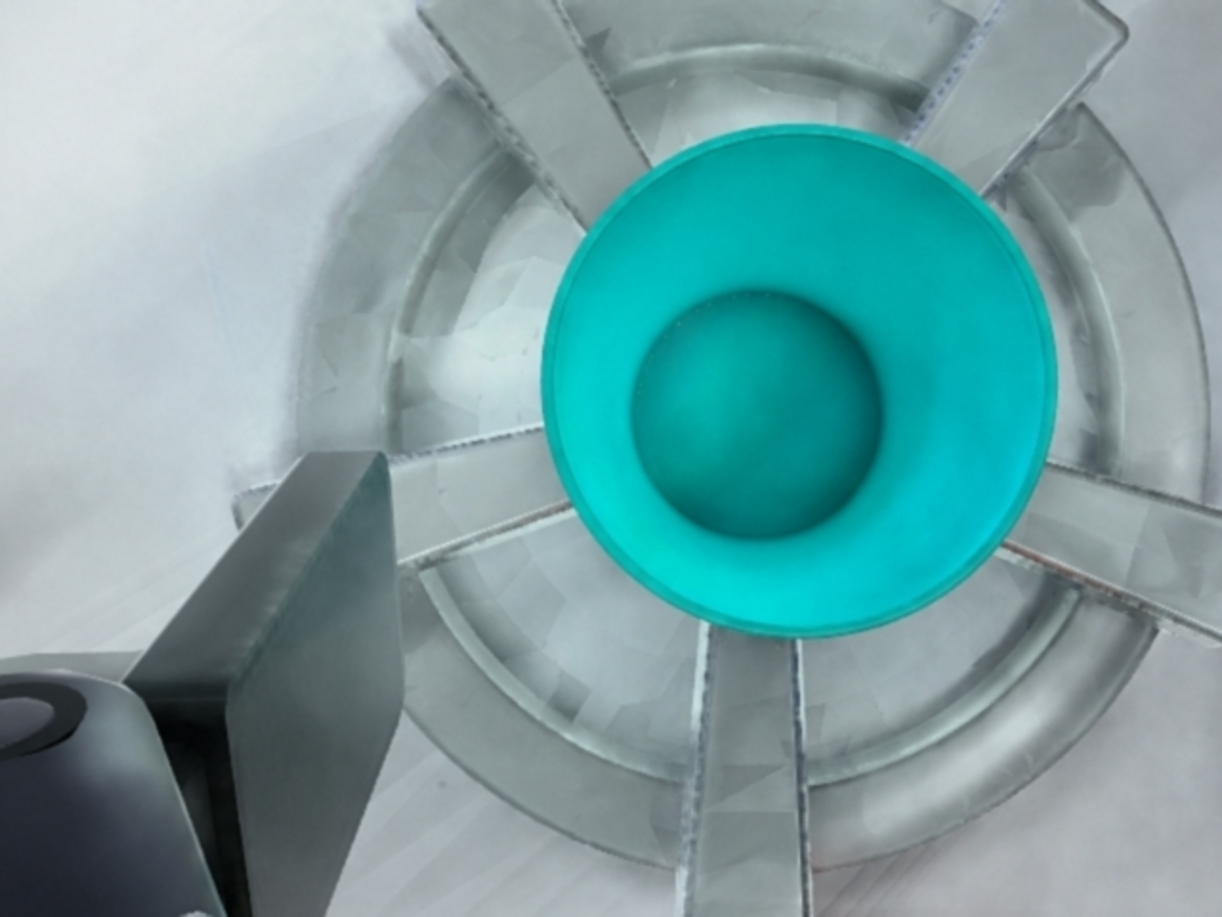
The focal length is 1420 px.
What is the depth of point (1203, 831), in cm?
21.3
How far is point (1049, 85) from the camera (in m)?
0.19
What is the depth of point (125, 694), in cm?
6.4
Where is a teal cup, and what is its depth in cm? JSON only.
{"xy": [812, 381], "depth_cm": 19.8}
